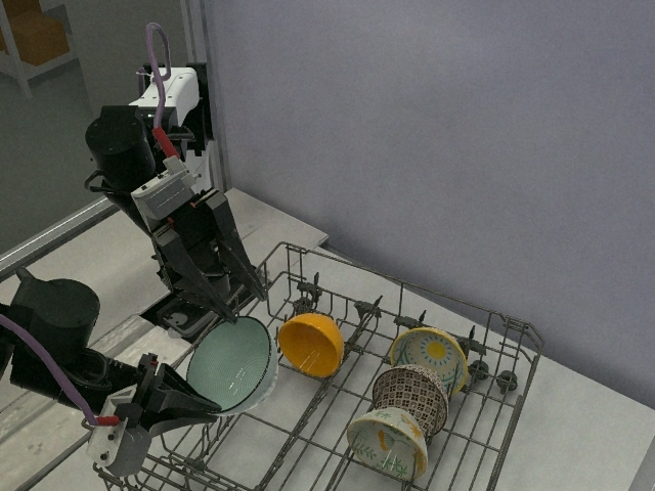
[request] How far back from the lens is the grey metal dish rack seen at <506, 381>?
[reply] 113.0cm
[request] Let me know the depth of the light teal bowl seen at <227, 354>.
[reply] 81.3cm
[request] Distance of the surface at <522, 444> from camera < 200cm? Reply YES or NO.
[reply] YES
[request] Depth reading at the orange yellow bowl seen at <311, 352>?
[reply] 116.4cm
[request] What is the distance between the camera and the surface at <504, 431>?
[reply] 110.4cm
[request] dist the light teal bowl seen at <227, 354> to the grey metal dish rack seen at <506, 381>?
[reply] 52.0cm
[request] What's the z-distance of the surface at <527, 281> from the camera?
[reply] 118.8cm
